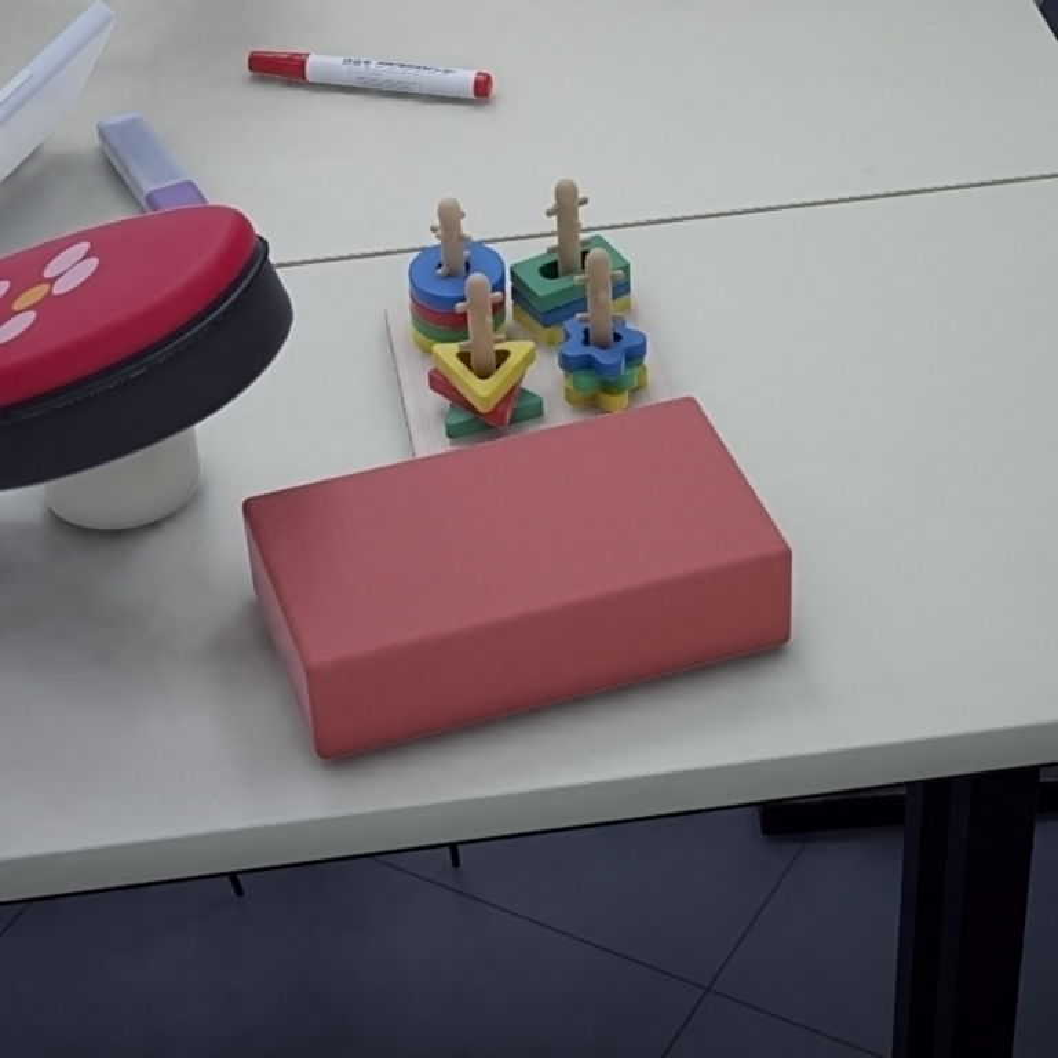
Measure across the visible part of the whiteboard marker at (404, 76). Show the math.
True size: about 10.5 cm
Edges: (305, 66), (492, 86)
Size in the image = sqrt((492 - 305)^2 + (86 - 66)^2) = 188 px
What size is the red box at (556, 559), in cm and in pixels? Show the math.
True size: about 20.4 cm
Edges: (270, 633), (764, 507)
Size in the image = sqrt((764 - 270)^2 + (633 - 507)^2) = 510 px
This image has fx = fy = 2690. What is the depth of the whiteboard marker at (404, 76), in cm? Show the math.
Depth = focal length * true size / size in the image = 2690 * 10.5 / 188 = 150.2 cm
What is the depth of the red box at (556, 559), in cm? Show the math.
Depth = focal length * true size / size in the image = 2690 * 20.4 / 510 = 107.6 cm
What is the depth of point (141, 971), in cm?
200.2
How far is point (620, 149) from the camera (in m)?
1.403
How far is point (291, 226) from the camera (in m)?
1.360
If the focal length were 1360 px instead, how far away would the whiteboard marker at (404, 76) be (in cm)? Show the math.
Depth = focal length * true size / size in the image = 1360 * 10.5 / 188 = 76.0 cm
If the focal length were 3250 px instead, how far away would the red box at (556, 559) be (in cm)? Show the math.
Depth = focal length * true size / size in the image = 3250 * 20.4 / 510 = 130.0 cm
